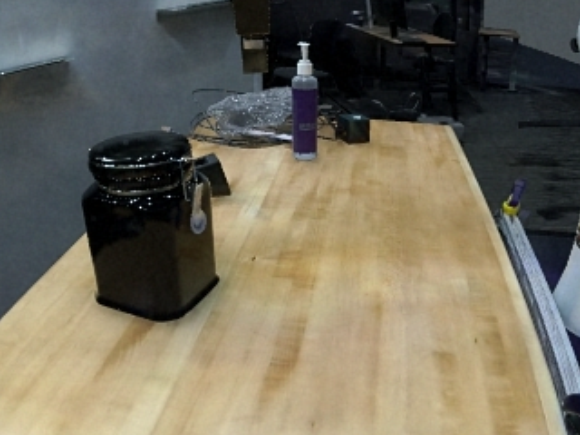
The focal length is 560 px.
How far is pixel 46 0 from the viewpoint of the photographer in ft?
3.803

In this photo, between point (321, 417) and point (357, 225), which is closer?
point (321, 417)

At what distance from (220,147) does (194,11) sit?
25.55 inches

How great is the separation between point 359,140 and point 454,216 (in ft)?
1.207

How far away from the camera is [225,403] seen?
18.44 inches

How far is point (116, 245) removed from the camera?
0.553 m

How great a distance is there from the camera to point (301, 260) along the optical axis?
707 mm

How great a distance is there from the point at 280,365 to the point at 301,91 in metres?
0.604

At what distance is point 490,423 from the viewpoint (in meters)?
0.451

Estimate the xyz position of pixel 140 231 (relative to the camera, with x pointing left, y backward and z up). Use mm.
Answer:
(144, -533, -12)

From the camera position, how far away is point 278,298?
62.6 centimetres

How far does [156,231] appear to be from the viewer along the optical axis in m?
0.533

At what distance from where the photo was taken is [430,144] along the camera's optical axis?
1178mm

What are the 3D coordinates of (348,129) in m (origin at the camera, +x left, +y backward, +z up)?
(-0.122, -1.140, 0.178)

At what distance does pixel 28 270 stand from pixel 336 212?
0.877m

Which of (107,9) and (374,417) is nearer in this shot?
(374,417)
